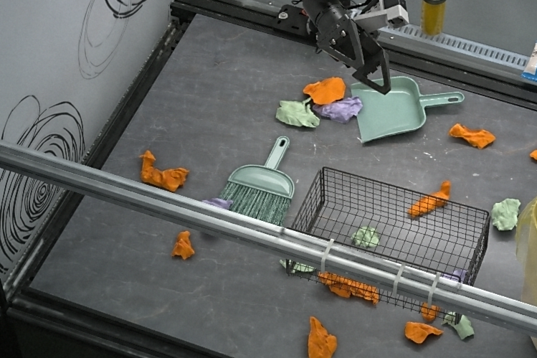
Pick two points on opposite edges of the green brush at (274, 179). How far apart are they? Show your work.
True size ≈ 10.7 cm
Edge pixels: (239, 167), (294, 186)
Size in pixels = √((294 − 239)² + (186 − 167)²) = 58 px
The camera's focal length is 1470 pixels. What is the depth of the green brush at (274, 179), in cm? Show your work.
Depth = focal length × true size / size in pixels = 1470 × 10.7 / 58 = 271.2 cm
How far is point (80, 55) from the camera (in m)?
2.577
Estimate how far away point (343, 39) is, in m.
2.363
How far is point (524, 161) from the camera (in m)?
2.694
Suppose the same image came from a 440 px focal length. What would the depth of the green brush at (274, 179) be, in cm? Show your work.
Depth = focal length × true size / size in pixels = 440 × 10.7 / 58 = 81.2 cm
